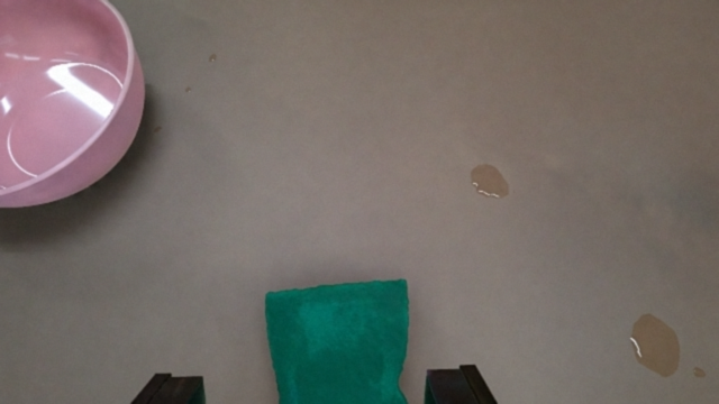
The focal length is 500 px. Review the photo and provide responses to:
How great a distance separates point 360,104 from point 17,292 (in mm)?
223

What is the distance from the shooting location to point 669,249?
271 millimetres

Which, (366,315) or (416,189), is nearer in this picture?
(366,315)

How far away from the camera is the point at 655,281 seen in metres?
0.265

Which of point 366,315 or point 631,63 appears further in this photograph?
point 631,63

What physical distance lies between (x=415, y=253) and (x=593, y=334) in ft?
0.326

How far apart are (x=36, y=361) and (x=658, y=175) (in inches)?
14.01

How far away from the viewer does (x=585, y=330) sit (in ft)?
0.841

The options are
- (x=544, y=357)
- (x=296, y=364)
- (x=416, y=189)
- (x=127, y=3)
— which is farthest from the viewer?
(x=127, y=3)

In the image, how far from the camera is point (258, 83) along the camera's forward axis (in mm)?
324

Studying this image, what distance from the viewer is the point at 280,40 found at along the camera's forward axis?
0.336 meters

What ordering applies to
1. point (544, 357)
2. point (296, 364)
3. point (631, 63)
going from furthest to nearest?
1. point (631, 63)
2. point (544, 357)
3. point (296, 364)

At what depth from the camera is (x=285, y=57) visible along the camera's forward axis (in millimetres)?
331

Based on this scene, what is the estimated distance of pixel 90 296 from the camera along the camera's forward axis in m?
0.274

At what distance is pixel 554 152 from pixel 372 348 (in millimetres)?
161

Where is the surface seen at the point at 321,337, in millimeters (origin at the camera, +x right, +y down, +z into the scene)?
(-17, 63, 232)

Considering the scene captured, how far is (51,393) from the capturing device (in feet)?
0.837

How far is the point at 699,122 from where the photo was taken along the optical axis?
30.0 cm

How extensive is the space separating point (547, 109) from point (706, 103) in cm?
9.5

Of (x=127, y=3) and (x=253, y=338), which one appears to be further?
(x=127, y=3)

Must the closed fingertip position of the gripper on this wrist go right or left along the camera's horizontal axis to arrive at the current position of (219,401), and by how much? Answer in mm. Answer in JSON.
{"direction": "left", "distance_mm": 57}

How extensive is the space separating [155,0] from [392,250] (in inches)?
9.76

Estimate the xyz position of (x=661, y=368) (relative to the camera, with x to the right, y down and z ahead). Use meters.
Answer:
(0.149, 0.082, 0.247)

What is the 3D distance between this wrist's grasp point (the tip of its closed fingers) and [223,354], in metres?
0.111

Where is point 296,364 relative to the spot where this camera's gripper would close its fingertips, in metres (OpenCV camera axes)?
(-0.016, 0.014, 0.062)

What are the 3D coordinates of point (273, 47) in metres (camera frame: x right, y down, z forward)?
(-0.057, -0.103, 0.334)

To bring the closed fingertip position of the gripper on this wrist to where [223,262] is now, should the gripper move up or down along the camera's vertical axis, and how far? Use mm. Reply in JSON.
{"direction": "up", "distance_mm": 26}
